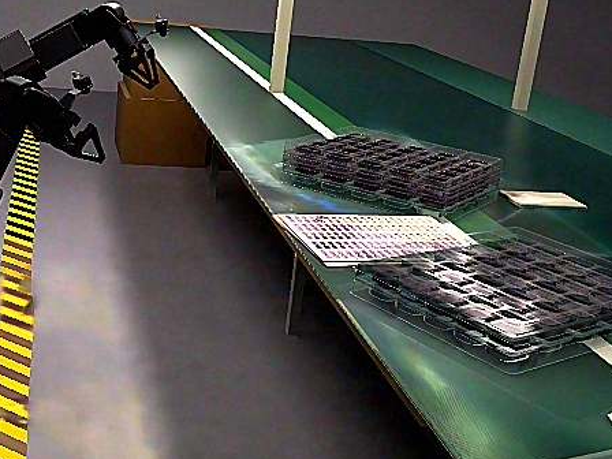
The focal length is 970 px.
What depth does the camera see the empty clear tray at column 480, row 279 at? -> 1.44 m
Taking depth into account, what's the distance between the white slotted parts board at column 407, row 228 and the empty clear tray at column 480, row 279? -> 0.37 m
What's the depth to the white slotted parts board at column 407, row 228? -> 1.79 m
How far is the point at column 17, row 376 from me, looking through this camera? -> 2.85 m
